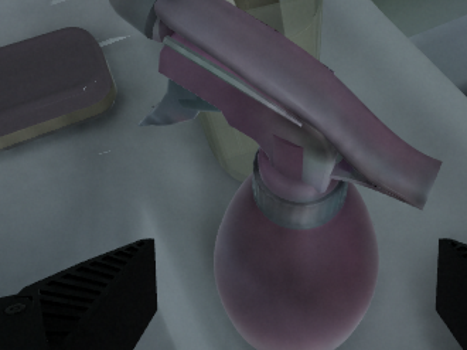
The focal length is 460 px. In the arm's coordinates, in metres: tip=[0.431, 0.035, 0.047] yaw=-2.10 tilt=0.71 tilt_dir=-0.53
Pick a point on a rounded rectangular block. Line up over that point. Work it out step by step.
Rounded rectangular block: at (7, 139)
Going straight down, the gripper lands at: (293, 302)
Gap right in the picture ≈ -0.188 m
Gap up in the picture ≈ 0.102 m
Picture right, in the arm's axes = (cos(yaw), sin(yaw)) = (cos(-2.10), sin(-2.10)) = (-0.505, -0.863)
Picture up, in the arm's axes = (-sin(yaw), cos(yaw)) = (0.863, -0.505)
Move = gap right * picture right + gap up * picture up = -0.188 * (-0.505, -0.863) + 0.102 * (0.863, -0.505) = (0.183, 0.111) m
Target = tip + move = (0.431, 0.035) + (0.183, 0.111) = (0.614, 0.146) m
Length of the move = sqrt(0.183^2 + 0.111^2) = 0.214 m
Lined up to begin with (within 0.02 m)? 0.214 >= 0.02, so no
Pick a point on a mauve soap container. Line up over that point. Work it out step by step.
Mauve soap container: at (0, 104)
Going straight down, the gripper lands at: (293, 302)
Gap right in the picture ≈ -0.189 m
Gap up in the picture ≈ 0.118 m
Picture right, in the arm's axes = (cos(yaw), sin(yaw)) = (cos(-2.10), sin(-2.10)) = (-0.505, -0.863)
Picture up, in the arm's axes = (-sin(yaw), cos(yaw)) = (0.863, -0.505)
Move = gap right * picture right + gap up * picture up = -0.189 * (-0.505, -0.863) + 0.118 * (0.863, -0.505) = (0.197, 0.104) m
Target = tip + move = (0.431, 0.035) + (0.197, 0.104) = (0.628, 0.139) m
Length of the move = sqrt(0.197^2 + 0.104^2) = 0.223 m
Lined up to begin with (within 0.02 m)? 0.223 >= 0.02, so no
